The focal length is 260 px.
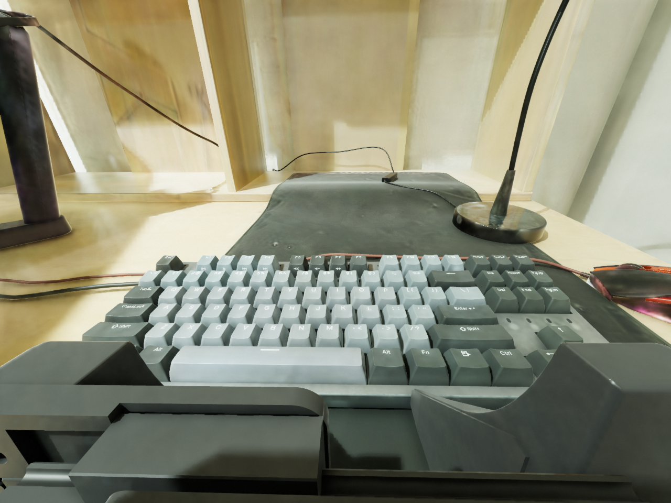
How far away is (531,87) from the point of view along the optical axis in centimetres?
31.2

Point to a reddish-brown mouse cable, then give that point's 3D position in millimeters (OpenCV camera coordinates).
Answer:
[34, 282], at (-329, 34, 284)

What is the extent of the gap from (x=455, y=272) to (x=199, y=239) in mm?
346

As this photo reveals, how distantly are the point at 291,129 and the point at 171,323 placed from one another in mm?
696

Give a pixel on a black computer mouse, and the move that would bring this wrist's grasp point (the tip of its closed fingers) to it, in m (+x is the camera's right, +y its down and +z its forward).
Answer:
[638,296], offset (0.253, -0.042, 0.075)

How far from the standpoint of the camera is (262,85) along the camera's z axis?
70.2 cm

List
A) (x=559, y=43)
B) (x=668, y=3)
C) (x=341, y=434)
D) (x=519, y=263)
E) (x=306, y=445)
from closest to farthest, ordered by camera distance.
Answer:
(x=306, y=445), (x=341, y=434), (x=519, y=263), (x=559, y=43), (x=668, y=3)

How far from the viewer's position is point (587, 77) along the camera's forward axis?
66.4cm

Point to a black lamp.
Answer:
(484, 217)

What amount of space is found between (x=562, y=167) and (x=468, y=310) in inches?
34.15

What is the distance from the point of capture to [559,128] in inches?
28.37

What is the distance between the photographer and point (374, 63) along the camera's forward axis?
0.618 meters

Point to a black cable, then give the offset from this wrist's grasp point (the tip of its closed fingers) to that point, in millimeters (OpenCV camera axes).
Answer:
(17, 296), offset (-323, -36, 113)

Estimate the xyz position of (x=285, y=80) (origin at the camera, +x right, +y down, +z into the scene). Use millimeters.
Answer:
(-134, -457, 695)

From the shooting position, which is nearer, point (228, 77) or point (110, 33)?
point (228, 77)

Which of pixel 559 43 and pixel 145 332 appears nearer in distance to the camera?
pixel 145 332

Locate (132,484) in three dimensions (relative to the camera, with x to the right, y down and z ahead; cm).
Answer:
(-2.4, 2.7, 3.0)

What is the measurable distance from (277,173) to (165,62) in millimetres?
366

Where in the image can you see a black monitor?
(30, 188)

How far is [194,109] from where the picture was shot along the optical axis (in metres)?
0.684

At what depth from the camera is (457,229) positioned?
39.1 cm

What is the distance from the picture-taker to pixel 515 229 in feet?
1.106
